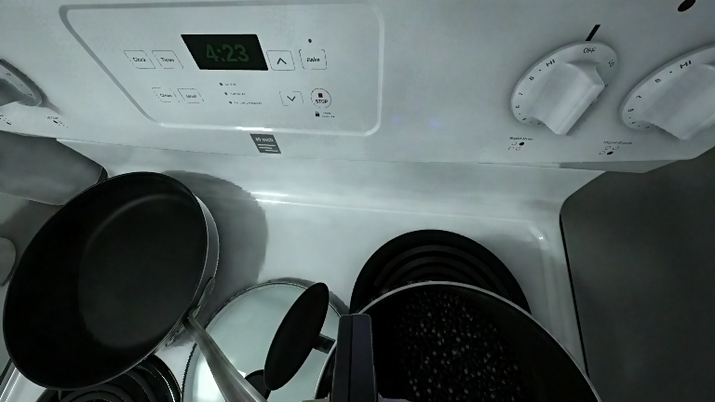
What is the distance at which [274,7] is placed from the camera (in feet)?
0.463

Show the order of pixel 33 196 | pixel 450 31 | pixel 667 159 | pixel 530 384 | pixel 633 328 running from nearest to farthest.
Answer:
pixel 450 31
pixel 667 159
pixel 530 384
pixel 633 328
pixel 33 196

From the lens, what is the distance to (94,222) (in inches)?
14.23

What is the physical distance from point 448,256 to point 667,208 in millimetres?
308

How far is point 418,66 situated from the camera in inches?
6.10

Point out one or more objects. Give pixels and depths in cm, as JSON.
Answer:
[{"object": "large black frying pan", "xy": [99, 283], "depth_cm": 33.7}, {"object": "black pot", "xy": [548, 371], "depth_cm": 21.3}, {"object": "stove knob", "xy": [684, 83], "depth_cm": 13.6}]

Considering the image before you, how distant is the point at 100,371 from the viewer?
276 millimetres

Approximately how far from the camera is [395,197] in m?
0.345

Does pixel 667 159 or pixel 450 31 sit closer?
pixel 450 31

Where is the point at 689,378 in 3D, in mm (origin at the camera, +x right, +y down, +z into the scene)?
(377, 201, 255)

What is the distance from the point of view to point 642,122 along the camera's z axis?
6.25 inches

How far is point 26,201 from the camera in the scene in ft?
1.350

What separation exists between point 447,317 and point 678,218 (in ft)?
1.165

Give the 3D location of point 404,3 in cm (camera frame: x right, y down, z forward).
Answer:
(2.7, -11.4, 13.0)

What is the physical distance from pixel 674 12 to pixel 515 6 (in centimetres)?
8.1

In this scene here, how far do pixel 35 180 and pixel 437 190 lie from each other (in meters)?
0.607

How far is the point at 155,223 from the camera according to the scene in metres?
0.361

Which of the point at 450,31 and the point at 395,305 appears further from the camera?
the point at 395,305
